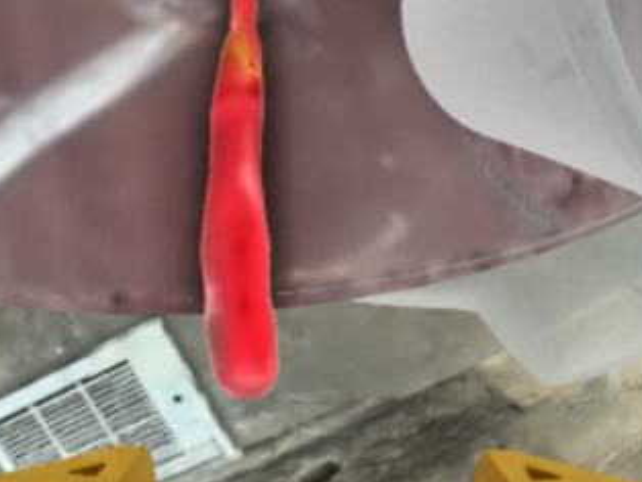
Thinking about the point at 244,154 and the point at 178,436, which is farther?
the point at 178,436

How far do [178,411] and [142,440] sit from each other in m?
0.088

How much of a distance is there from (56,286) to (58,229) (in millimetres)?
20

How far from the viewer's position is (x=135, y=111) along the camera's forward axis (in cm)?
18.4

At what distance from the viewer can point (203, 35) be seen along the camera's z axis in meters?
0.183

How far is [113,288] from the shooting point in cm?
19.4

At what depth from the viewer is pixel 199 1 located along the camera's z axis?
18.0cm

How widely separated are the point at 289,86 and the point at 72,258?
0.301 feet

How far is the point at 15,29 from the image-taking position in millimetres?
171

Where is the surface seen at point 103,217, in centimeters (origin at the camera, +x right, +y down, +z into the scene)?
(-7.2, -0.8, 18.9)

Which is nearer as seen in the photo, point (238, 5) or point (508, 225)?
point (238, 5)

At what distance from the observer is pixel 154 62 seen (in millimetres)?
182

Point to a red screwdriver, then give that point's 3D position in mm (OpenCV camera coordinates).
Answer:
(225,313), at (-29, 22, 180)

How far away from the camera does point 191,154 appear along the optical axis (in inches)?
7.47

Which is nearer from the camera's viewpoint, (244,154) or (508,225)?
(244,154)

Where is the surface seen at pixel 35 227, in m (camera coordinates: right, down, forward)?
(-0.095, -0.005, 0.186)

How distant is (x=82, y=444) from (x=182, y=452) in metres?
0.179

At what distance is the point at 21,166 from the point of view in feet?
0.594
